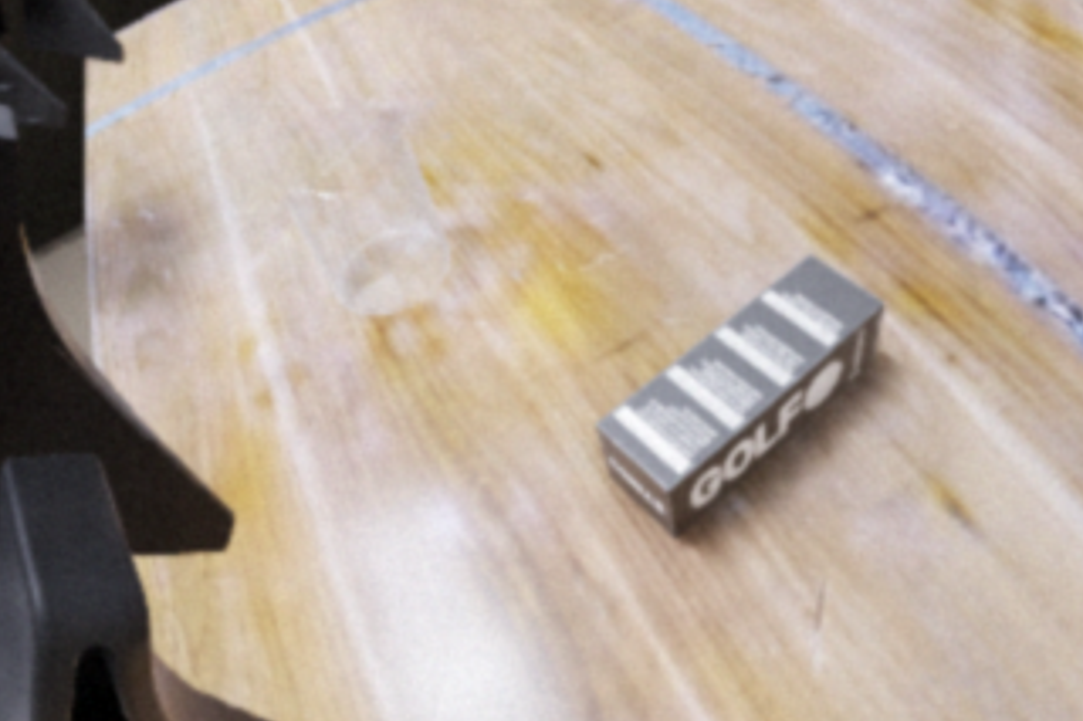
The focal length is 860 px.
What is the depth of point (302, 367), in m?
0.451
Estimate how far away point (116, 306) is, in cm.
52.1
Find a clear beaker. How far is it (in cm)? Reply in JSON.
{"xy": [377, 198], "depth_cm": 40.1}
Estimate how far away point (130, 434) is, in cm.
17.3
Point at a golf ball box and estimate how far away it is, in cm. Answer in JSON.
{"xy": [658, 445], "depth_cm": 33.0}
